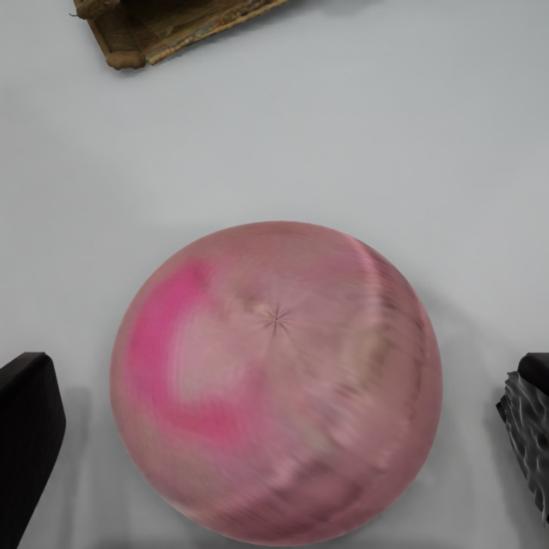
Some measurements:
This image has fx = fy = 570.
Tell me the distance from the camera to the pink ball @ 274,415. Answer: 9.3 cm
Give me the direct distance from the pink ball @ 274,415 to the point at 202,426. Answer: 1.3 cm
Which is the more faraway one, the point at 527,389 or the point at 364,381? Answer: the point at 527,389
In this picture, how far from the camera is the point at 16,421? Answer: 10.6 cm
